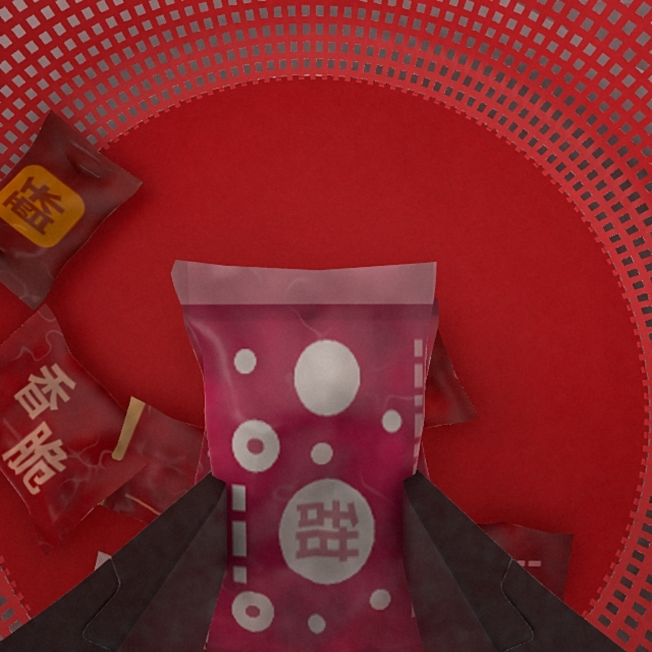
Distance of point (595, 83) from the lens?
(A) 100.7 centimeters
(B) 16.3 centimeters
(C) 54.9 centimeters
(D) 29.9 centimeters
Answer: B
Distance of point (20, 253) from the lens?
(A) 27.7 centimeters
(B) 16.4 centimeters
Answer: B
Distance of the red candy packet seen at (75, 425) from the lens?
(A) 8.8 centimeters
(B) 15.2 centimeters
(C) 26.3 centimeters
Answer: B
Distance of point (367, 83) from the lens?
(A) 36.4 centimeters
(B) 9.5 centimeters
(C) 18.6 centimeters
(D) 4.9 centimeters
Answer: C
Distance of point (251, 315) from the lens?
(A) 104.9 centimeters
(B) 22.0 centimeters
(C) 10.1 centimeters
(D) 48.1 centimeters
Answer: C
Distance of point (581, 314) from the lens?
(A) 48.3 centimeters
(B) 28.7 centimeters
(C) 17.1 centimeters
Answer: C
